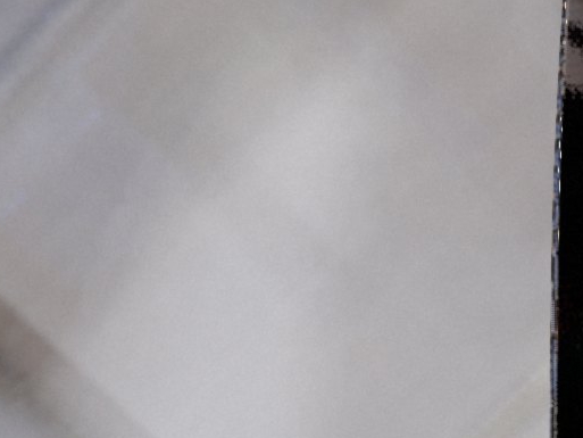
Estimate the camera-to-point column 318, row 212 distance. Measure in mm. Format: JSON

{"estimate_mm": 380}

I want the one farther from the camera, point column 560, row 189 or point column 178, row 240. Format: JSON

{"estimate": "point column 178, row 240"}

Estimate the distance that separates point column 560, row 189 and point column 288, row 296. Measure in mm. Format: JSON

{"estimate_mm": 237}

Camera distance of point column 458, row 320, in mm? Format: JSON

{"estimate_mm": 383}

